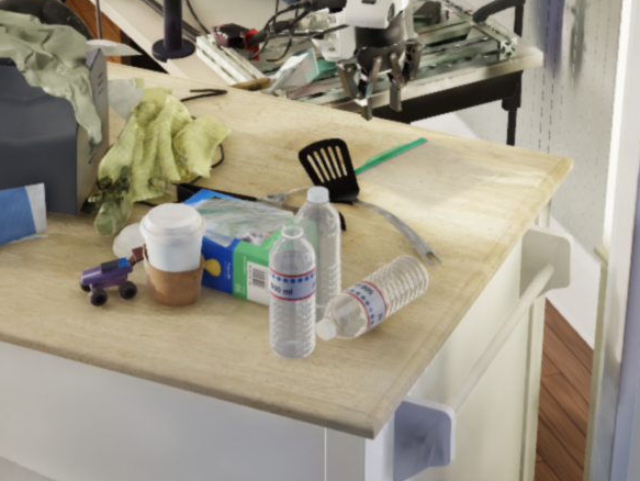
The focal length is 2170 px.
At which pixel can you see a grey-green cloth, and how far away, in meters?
[62, 51], 3.282 meters

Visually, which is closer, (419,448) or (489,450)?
(419,448)

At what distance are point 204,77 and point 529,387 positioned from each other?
2.642 ft

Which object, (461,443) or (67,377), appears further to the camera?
(461,443)

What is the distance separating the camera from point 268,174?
11.161 feet

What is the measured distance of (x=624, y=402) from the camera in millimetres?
3003

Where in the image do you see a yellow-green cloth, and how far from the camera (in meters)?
[168, 138], 3.380 meters

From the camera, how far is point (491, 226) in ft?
10.704

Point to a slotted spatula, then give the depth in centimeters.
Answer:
[338,188], 333.9 centimeters

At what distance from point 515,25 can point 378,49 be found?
2.928 ft

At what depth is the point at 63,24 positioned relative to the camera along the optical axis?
341.1 cm

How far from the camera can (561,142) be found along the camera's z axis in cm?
469.0

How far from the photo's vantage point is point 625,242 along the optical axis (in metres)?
2.892

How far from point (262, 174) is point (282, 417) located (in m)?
0.589

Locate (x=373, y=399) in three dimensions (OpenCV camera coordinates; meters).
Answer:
(0.071, 0.210, 2.875)

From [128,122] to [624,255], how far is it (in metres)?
0.857

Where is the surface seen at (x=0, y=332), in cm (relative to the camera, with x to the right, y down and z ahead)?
(-44.5, 12.8, 302.9)

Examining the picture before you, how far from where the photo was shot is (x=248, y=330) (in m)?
3.018

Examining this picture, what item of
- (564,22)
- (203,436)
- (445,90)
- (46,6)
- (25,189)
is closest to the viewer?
(203,436)

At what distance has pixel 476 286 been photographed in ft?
10.266
